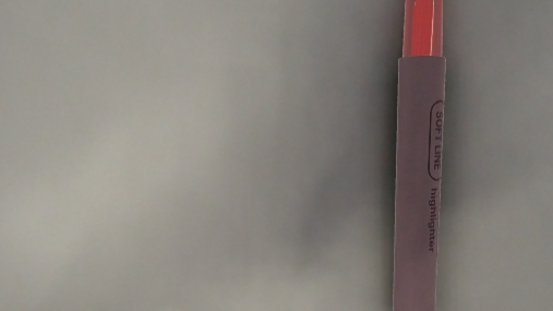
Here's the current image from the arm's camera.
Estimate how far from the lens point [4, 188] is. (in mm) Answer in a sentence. Point [4, 188] is at a depth of 137 millimetres.
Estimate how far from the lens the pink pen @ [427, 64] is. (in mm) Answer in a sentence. The pink pen @ [427, 64] is at a depth of 118 millimetres.
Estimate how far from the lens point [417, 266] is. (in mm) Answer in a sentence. Point [417, 266] is at a depth of 121 millimetres.
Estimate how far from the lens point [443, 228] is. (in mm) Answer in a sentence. Point [443, 228] is at a depth of 132 millimetres.
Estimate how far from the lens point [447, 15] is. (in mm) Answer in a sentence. Point [447, 15] is at a depth of 128 millimetres.
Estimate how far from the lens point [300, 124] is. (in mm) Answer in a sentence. Point [300, 124] is at a depth of 132 millimetres.
